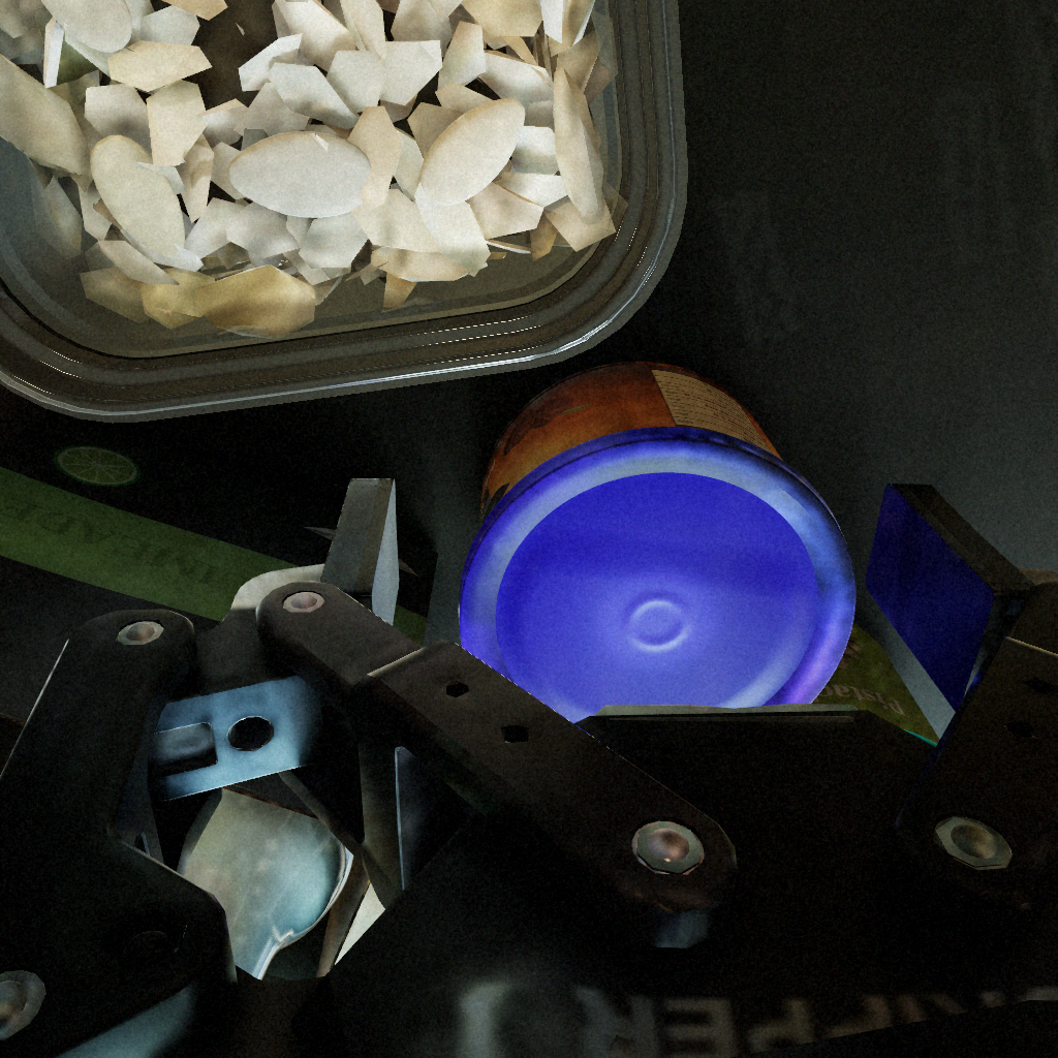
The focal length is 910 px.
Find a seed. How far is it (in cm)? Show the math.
Position in the image: (153, 210)
Edges: (113, 215), (167, 177)
Apparent span = √((167 − 113)² + (215 − 177)²) = 66 px
Actual span ≈ 1.4 cm
Distance = focal length × actual span ÷ apparent span = 910 × 1.4 ÷ 66 = 19.3 cm
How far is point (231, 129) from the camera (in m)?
0.182
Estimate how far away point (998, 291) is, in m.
0.234
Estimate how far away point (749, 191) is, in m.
0.223
